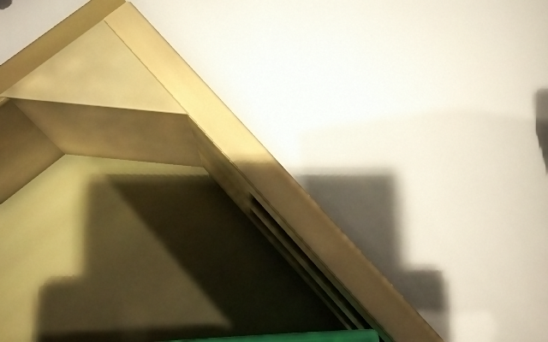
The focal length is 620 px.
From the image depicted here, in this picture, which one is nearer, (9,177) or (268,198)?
(268,198)

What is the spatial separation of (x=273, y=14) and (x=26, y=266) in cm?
11.8

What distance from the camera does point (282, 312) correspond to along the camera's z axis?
7.40 inches

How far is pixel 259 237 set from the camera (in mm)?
194

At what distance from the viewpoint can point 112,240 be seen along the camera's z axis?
19.2 cm

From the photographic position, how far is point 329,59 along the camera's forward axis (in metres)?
0.217

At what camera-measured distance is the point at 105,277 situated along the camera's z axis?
0.621 feet

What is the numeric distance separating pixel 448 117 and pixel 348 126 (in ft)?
0.113

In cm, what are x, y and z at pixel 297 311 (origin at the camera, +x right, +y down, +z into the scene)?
(0.7, 4.3, 18.8)

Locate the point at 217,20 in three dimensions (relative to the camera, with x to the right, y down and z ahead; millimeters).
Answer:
(-20, -53, 220)

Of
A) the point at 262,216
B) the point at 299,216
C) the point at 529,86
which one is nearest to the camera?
the point at 299,216

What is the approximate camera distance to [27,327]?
185 millimetres

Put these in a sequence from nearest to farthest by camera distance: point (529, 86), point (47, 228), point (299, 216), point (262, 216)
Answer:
point (299, 216), point (262, 216), point (47, 228), point (529, 86)

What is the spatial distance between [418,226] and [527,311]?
0.139 feet

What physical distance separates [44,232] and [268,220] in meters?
0.075

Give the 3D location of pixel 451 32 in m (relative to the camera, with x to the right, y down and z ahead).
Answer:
(0.063, -0.049, 0.221)

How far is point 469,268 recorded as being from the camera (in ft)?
0.651

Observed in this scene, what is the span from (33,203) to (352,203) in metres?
0.101

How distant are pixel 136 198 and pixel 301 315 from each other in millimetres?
63

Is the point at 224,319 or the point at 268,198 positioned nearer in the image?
the point at 268,198

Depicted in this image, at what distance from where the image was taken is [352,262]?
0.144m

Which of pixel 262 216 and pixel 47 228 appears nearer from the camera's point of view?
pixel 262 216

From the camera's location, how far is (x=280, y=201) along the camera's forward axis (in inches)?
5.79
